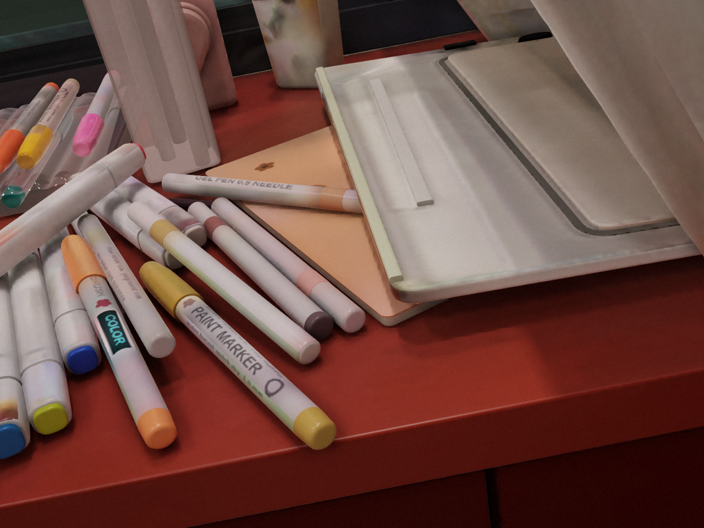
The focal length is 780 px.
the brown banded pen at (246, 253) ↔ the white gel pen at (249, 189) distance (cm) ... 5.7
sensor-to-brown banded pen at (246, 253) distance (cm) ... 33.1
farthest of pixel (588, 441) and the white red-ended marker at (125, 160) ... white red-ended marker at (125, 160)
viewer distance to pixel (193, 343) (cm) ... 29.9
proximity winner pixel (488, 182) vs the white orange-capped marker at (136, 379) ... white orange-capped marker at (136, 379)
